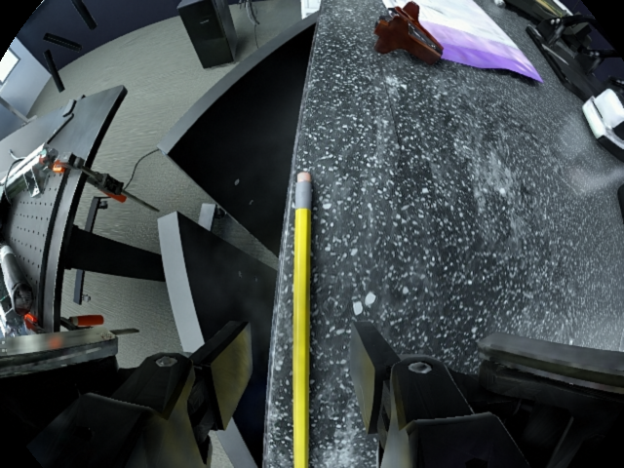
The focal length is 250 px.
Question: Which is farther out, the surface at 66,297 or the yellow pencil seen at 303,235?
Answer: The surface at 66,297.

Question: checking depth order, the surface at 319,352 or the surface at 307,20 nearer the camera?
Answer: The surface at 319,352.

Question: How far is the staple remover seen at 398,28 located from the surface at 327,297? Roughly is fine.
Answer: 0.18 m.

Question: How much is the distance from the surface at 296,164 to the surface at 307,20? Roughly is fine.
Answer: 0.24 m.

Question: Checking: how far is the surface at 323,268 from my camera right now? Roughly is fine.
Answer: 0.11 m.

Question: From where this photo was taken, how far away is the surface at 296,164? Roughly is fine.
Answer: 0.13 m.

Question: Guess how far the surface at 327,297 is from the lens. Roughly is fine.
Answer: 0.11 m.

